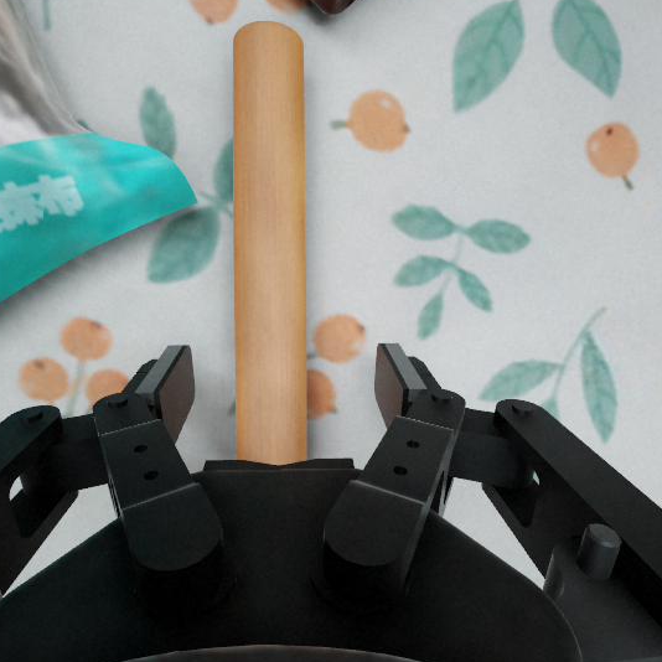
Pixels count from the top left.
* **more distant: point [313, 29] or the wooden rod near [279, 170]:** Point [313, 29]
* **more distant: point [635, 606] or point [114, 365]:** Point [114, 365]
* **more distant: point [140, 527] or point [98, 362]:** Point [98, 362]
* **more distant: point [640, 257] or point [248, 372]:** Point [640, 257]
